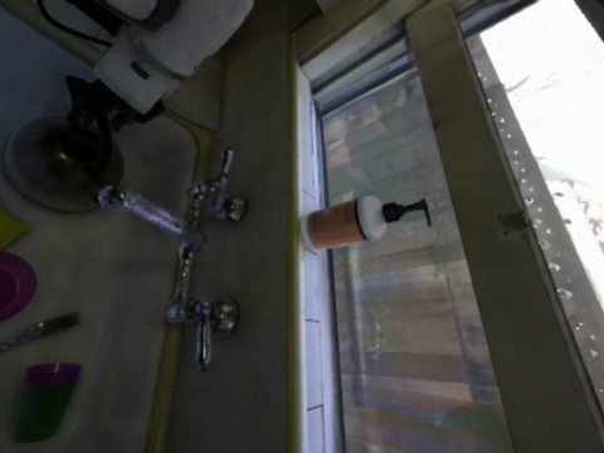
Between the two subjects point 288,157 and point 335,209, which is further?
point 288,157

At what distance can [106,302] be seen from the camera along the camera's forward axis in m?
0.539

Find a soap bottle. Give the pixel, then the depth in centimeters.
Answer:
[365, 214], 37.7 centimeters

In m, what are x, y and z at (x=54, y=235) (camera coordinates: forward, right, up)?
(0.494, -0.511, -0.019)

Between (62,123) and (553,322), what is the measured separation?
764mm

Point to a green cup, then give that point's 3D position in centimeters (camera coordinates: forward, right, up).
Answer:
(34, 405), at (37.6, -42.3, -28.1)

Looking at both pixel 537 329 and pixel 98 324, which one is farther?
pixel 98 324

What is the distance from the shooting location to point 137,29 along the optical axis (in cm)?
27.5

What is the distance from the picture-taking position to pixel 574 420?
25.2 cm

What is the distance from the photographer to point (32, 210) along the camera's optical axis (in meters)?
0.474

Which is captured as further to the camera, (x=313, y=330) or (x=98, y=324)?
(x=98, y=324)

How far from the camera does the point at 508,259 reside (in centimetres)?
31.5

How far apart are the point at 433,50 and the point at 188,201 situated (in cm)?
56.0

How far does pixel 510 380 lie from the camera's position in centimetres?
28.2

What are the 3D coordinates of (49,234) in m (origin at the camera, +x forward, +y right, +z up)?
(0.488, -0.515, -0.016)

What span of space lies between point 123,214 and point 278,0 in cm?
71.5

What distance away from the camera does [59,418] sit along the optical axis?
15.79 inches

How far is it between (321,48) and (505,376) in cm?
62.4

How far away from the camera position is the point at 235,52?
0.783m
